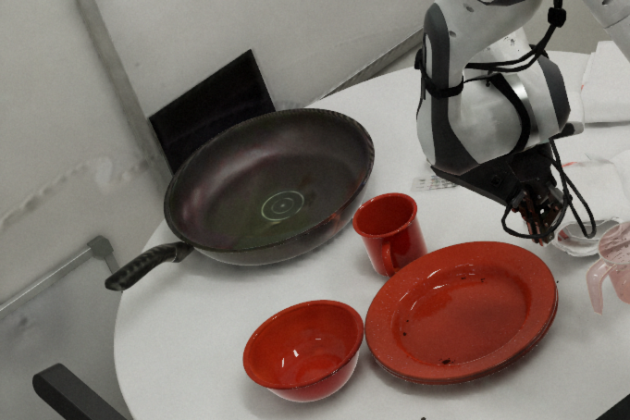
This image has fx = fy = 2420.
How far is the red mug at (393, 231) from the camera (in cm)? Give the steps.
True size ≈ 8.1 cm
Opposite edges: (364, 246), (417, 219)
Apparent size = √((417 - 364)² + (246 - 219)²) = 59 px
Distance = focal length × true size / apparent size = 2420 × 8.1 / 59 = 332.2 cm
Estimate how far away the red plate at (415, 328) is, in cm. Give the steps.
True size ≈ 25.9 cm
Opposite edges: (366, 343), (554, 280)
Apparent size = √((554 - 366)² + (343 - 280)²) = 198 px
Distance = focal length × true size / apparent size = 2420 × 25.9 / 198 = 316.6 cm
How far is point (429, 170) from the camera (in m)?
3.465
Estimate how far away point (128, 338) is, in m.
3.377
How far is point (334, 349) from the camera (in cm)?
321.9
